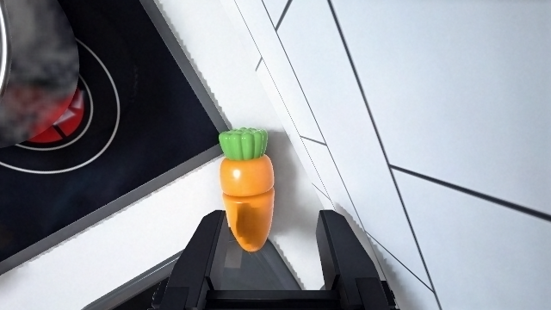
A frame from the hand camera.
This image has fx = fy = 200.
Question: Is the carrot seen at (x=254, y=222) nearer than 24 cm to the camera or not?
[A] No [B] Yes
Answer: B

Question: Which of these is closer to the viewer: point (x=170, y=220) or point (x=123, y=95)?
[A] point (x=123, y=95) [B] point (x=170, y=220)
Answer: A

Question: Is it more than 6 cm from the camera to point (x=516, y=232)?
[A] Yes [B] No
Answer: B

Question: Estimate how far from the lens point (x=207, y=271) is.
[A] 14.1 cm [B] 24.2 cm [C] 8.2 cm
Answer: C

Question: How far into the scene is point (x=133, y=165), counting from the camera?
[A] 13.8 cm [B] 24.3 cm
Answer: A

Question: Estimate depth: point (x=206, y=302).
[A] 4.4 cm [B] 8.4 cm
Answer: B

